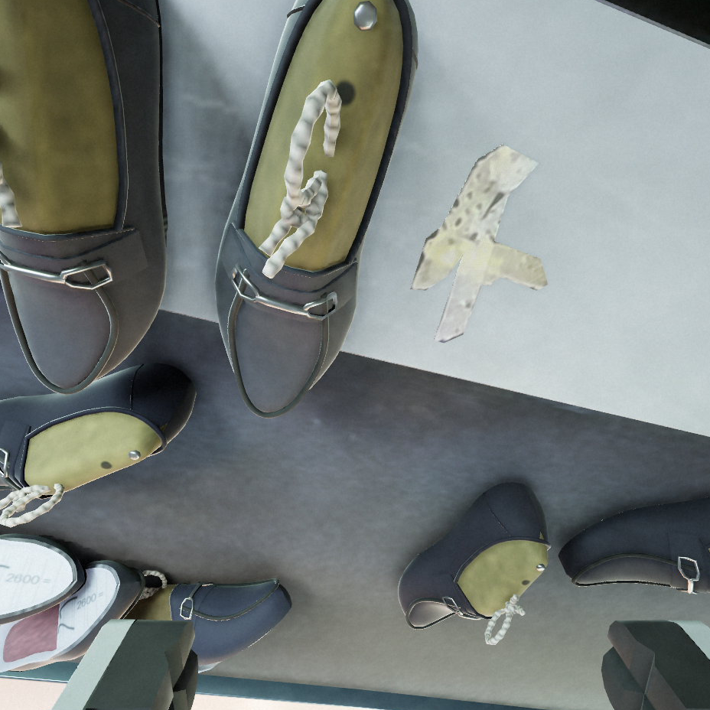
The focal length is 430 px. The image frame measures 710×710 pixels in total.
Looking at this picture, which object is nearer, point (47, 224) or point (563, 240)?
point (47, 224)

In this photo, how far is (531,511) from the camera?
413 millimetres

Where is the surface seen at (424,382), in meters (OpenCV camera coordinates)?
(0.059, 0.024, 0.373)

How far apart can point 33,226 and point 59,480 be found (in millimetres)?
203

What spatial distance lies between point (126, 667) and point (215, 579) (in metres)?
0.532

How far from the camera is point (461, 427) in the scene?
40.3 centimetres

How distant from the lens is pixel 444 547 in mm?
473

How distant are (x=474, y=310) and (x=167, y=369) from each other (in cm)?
23.9

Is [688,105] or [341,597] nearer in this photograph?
[688,105]

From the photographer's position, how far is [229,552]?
497 millimetres

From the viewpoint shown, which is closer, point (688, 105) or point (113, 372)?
point (688, 105)

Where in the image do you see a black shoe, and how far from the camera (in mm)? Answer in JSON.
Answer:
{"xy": [457, 579], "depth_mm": 445}

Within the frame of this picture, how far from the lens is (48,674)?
61.9cm

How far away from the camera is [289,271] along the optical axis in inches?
7.29

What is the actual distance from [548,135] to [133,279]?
0.777ft

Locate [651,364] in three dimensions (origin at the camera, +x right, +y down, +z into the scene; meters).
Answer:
(0.217, 0.007, 0.325)

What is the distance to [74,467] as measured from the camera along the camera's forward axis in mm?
295

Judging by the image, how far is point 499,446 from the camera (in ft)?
1.372
